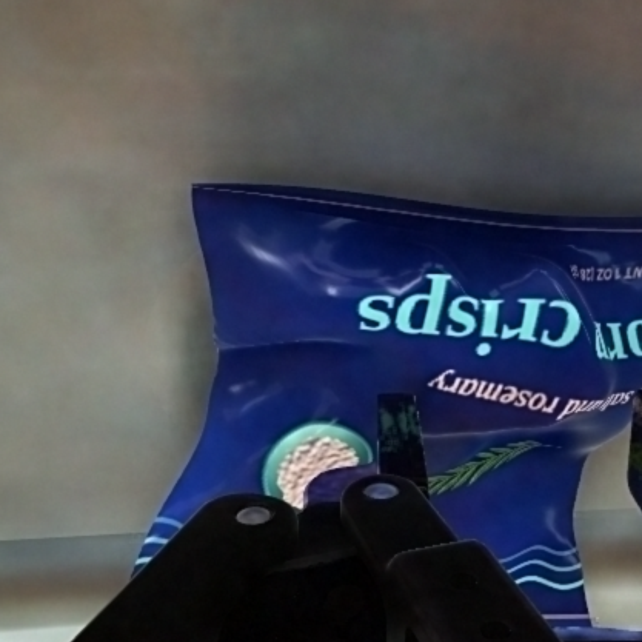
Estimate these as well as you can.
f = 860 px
Determine whether the gripper is lined up with point (242, 314) to a tolerance of 1 inch.
no
Must the jaws be moved left so they line up with point (291, 427)?
yes
Looking at this frame, how far are the fingertips from point (604, 76) in inches? Reply in plain English.
Close to 3.1 inches.
